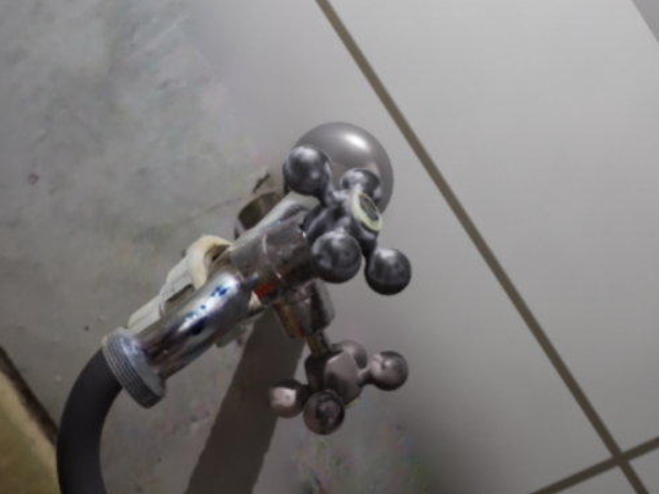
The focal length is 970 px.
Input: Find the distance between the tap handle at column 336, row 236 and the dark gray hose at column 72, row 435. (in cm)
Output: Around 17.8 cm, point to point.
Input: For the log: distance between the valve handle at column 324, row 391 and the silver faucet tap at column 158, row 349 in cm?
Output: I'd say 8.1 cm.
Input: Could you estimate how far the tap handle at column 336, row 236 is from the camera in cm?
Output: Its depth is about 29.3 cm.
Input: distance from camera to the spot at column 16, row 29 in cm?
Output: 47.6 cm or so.
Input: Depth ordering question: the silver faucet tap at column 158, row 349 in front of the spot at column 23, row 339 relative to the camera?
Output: yes
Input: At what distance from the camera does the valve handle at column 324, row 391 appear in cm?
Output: It's about 36.3 cm away.
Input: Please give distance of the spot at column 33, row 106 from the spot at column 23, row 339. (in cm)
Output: Best guess: 12.8 cm.
